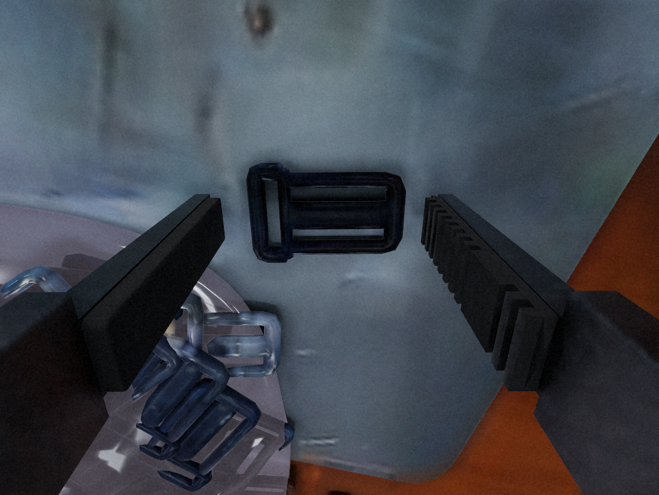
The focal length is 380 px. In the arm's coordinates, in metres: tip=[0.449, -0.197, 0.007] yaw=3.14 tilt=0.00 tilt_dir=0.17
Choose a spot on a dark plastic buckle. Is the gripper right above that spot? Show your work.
Dark plastic buckle: at (308, 214)
Where the gripper would land: (324, 208)
Offset right in the picture ≈ -0.005 m
Offset up in the picture ≈ -0.001 m
Picture right, in the arm's axes = (cos(yaw), sin(yaw)) = (cos(3.14), sin(3.14)) = (-1.000, 0.002)
Picture up, in the arm's axes = (-sin(yaw), cos(yaw)) = (-0.002, -1.000)
Move = offset right × picture right + offset up × picture up = -0.005 × (-1.000, 0.002) + (-0.001) × (-0.002, -1.000) = (0.005, 0.001) m
New position = tip + move = (0.449, -0.197) + (0.005, 0.001) = (0.454, -0.196) m
Length of the move = √(0.005² + 0.001²) = 0.005 m
Lined up (within 0.02 m)? 0.005 < 0.02, so yes
